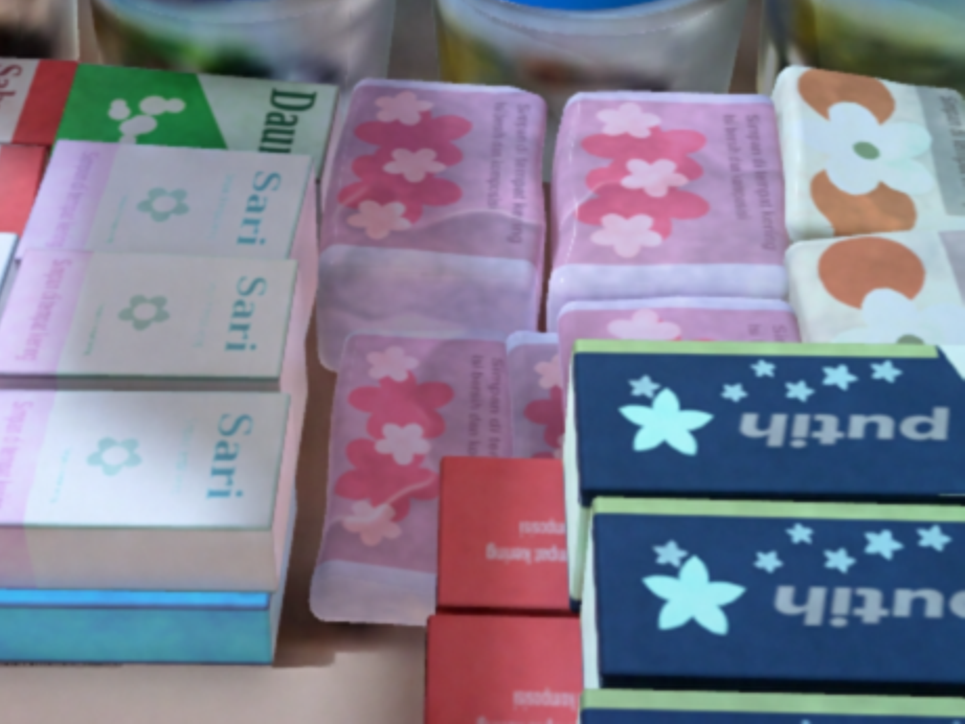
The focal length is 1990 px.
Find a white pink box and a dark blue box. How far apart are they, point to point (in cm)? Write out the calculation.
White pink box: pixel (36, 461), depth ~ 51.9 cm
Dark blue box: pixel (901, 394), depth ~ 40.9 cm
Difference across the image ~ 20.1 cm
Depth difference = 51.9 - 40.9 = 11.0 cm
Distance = sqrt(difference across the image**2 + depth difference**2) = sqrt(20.1**2 + 11.0**2) = 22.9 cm
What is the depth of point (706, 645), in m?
0.36
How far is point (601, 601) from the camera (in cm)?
37.0
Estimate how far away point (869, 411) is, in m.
0.41
